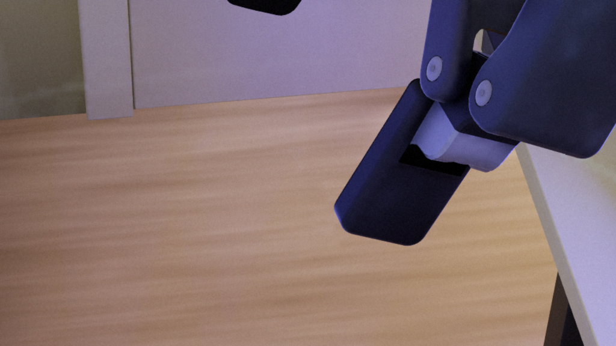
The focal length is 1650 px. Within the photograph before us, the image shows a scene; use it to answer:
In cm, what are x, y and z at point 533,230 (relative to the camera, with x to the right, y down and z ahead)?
(30.2, 7.8, 220.9)

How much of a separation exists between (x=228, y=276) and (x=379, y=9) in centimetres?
47.0

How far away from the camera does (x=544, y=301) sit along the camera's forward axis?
6.902 feet

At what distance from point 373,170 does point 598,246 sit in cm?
72.6

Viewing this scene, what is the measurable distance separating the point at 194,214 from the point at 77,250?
16.7 cm

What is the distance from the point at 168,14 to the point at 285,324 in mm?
495

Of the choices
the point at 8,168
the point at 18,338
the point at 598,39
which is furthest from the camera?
the point at 8,168

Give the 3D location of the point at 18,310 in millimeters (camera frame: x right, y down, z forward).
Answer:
(-363, 173, 2069)

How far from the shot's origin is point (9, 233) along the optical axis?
2181 mm

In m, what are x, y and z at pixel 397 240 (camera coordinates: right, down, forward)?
(0.020, 0.015, 0.362)

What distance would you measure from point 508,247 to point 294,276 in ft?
0.946

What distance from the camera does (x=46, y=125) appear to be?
7.751 feet

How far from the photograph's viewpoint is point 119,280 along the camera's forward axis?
211.6 cm

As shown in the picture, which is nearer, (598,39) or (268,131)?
(598,39)

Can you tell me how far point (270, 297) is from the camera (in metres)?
2.098

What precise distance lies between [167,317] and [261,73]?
0.464 metres

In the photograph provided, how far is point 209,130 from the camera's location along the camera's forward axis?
2.362 metres

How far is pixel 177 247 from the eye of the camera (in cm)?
216.8

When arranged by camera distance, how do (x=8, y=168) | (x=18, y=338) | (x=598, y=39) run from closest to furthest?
(x=598, y=39)
(x=18, y=338)
(x=8, y=168)

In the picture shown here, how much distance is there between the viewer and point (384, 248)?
217.5 cm

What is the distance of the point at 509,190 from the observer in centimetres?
227.4

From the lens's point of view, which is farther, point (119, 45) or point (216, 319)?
point (119, 45)

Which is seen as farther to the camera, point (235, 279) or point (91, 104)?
point (91, 104)
